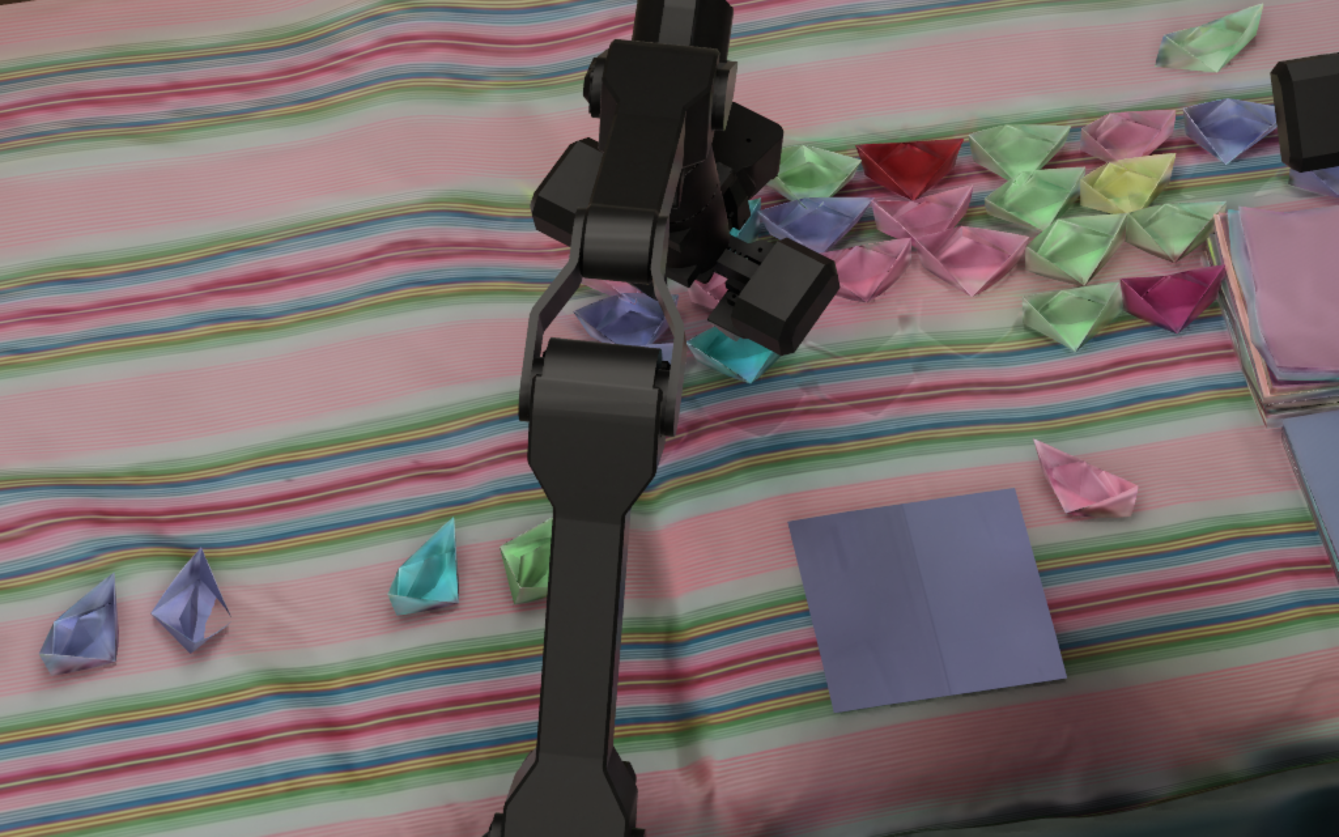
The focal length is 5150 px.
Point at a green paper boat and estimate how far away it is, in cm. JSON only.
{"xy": [999, 158], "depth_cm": 327.9}
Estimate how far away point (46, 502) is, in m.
3.102
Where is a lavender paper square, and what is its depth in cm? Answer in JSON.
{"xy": [935, 629], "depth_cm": 305.8}
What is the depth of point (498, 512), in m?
3.104
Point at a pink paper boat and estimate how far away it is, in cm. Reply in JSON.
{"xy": [939, 215], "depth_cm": 324.6}
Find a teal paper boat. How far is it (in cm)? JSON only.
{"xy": [440, 583], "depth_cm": 306.4}
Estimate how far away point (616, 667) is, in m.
2.776
